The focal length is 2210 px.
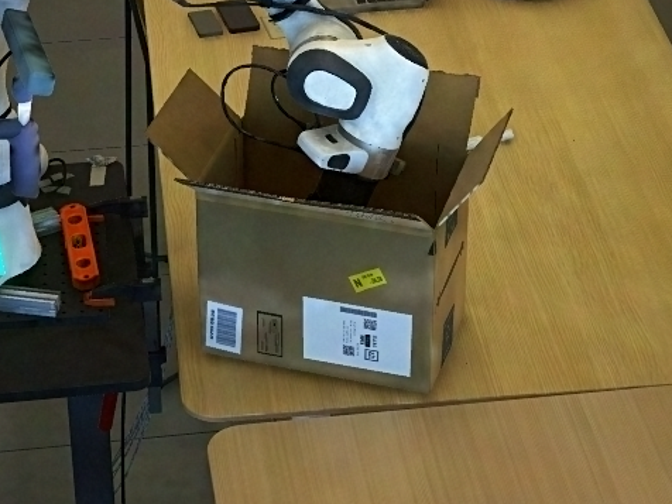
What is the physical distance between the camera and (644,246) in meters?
3.307

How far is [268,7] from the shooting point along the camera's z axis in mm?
2916

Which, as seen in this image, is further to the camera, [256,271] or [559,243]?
[559,243]

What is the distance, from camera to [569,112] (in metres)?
3.656

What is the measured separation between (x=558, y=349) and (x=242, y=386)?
0.445 meters

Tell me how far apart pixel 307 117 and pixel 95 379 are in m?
0.465

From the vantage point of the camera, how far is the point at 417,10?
3975mm

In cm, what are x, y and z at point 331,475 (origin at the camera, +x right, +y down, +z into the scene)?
(-0.6, 28.6, 284.6)

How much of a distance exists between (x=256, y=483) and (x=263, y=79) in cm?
59.3

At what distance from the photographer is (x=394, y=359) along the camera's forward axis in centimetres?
297.3

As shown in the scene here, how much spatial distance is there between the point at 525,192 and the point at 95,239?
0.678 metres

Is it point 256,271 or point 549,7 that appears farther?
point 549,7

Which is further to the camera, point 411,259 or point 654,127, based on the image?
point 654,127

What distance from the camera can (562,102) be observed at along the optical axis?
12.089 feet

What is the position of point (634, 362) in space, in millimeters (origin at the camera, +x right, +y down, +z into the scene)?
(412, 152, 3056)

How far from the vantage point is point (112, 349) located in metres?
3.038

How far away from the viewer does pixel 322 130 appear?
291.5cm
